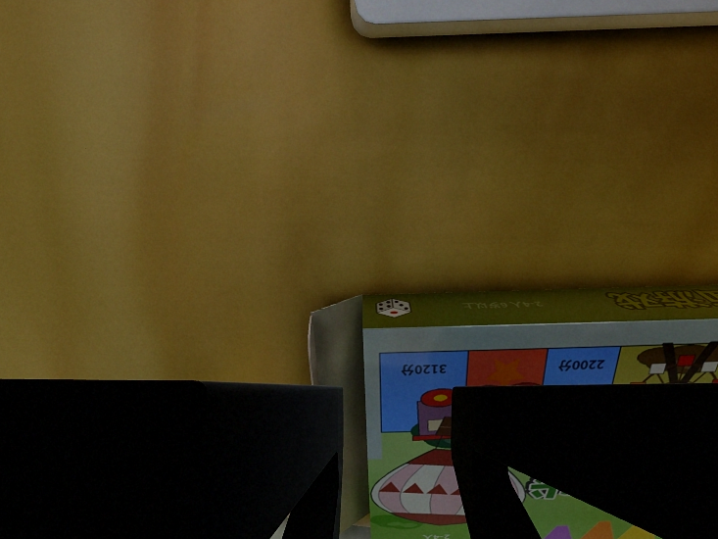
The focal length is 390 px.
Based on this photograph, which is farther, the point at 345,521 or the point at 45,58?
the point at 345,521

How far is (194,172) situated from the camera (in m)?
0.120

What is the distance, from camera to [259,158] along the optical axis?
0.118m

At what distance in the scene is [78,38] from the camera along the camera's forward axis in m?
0.105

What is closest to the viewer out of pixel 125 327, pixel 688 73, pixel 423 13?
pixel 423 13

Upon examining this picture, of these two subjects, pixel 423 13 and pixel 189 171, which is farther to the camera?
pixel 189 171

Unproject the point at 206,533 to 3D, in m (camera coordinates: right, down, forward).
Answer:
(-0.006, 0.011, 0.016)

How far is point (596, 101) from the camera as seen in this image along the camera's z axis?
110mm

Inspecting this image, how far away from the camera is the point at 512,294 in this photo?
5.16 inches

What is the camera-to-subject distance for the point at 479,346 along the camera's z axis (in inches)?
4.64

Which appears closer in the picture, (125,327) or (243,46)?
(243,46)

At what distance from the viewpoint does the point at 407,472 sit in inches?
5.40

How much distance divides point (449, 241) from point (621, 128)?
0.059 metres

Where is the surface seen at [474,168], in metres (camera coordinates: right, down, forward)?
(0.035, -0.031, 0.118)

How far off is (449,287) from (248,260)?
0.228 ft

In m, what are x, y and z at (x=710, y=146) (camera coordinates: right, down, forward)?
(0.105, -0.037, 0.115)

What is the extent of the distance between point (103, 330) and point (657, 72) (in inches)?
7.74

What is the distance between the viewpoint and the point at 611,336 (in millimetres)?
116

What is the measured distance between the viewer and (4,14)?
103mm

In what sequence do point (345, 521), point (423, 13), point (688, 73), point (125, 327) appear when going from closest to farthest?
point (423, 13) → point (688, 73) → point (125, 327) → point (345, 521)

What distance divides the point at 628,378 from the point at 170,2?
0.170 meters

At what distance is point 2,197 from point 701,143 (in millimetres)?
215

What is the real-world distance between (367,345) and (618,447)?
9.1 cm
